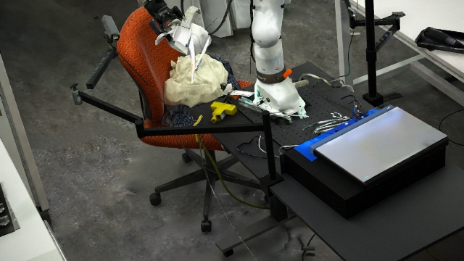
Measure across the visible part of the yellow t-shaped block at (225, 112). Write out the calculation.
Real size ≈ 9.2 cm
Opposite edges: (212, 112), (235, 112)
Apparent size = 235 − 212 = 23 px
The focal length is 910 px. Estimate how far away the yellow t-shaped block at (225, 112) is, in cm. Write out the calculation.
Depth = focal length × real size ÷ apparent size = 910 × 9.2 ÷ 23 = 364.0 cm
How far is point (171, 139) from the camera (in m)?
4.043
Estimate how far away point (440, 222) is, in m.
3.013
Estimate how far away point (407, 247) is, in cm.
293.3
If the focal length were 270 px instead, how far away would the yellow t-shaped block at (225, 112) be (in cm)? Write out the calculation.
Depth = focal length × real size ÷ apparent size = 270 × 9.2 ÷ 23 = 108.0 cm
